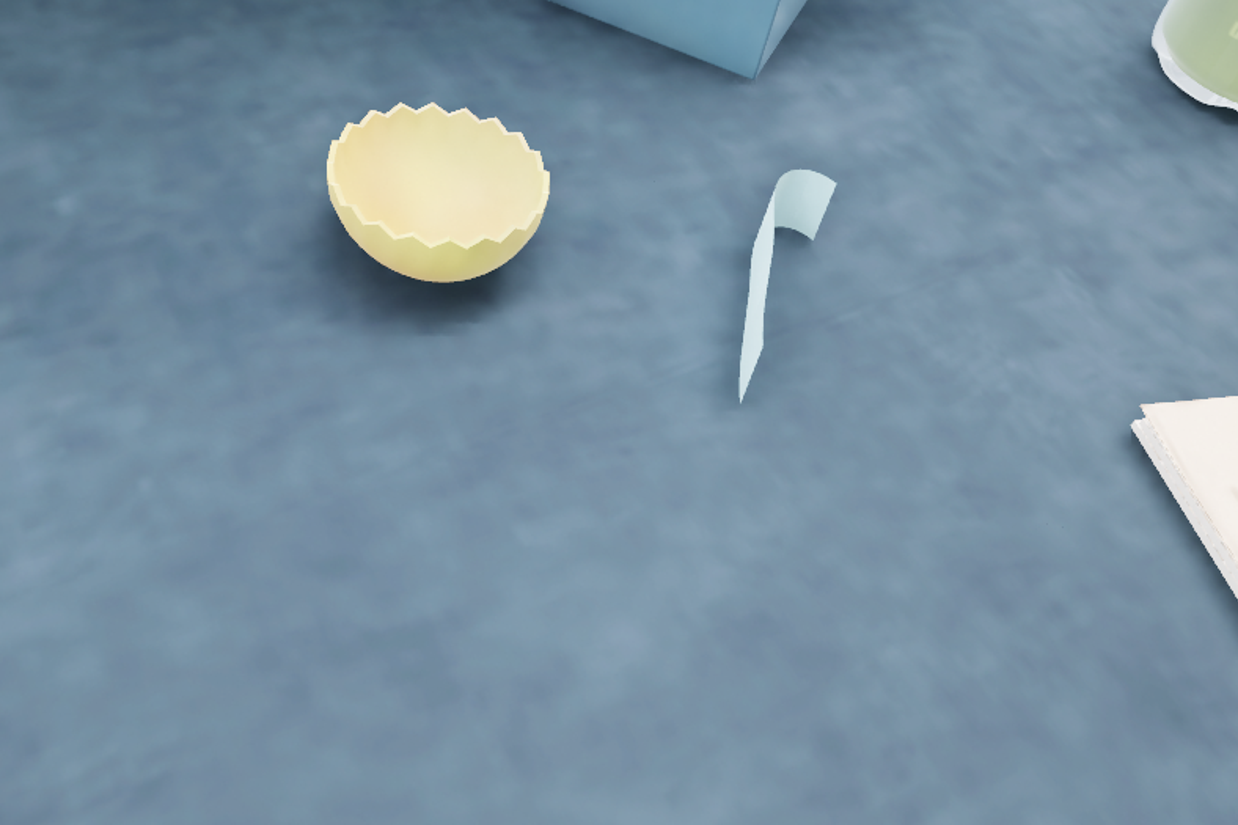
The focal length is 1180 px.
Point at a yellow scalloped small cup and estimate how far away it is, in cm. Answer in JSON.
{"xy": [434, 223], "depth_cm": 27.5}
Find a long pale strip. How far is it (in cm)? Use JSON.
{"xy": [802, 214], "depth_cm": 30.1}
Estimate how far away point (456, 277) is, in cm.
25.2
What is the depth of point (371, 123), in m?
0.26
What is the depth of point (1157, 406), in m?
0.27
